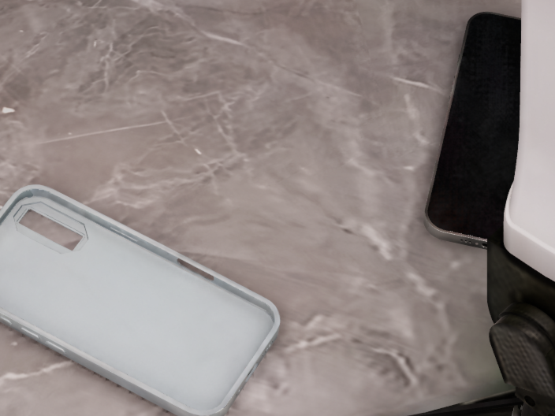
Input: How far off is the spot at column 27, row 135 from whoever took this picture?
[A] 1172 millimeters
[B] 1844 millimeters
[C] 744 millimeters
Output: A
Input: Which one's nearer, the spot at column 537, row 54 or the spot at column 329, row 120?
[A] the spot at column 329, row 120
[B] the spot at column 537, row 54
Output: B
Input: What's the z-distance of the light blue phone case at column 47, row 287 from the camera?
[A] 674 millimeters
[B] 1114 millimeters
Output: B
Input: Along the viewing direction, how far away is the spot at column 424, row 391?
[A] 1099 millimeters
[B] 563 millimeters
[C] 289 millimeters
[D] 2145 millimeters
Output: A
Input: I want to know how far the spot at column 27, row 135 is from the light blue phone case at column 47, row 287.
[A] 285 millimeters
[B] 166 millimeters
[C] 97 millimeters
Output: C
